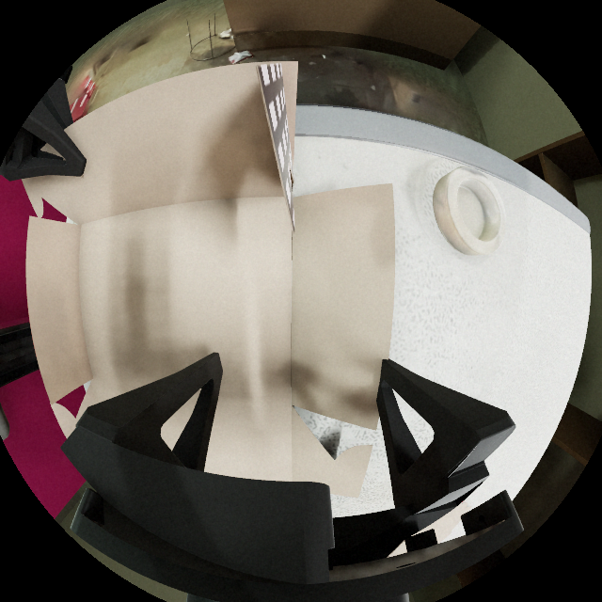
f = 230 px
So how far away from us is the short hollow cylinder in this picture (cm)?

12.6 cm

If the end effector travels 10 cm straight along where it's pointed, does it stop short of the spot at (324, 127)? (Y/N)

N

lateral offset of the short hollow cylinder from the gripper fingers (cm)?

13.6 cm to the right

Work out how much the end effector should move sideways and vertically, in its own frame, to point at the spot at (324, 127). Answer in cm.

1.8 cm to the right, 13.2 cm up

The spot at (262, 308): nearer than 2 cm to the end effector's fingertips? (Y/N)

N

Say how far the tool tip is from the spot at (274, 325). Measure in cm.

2.9 cm

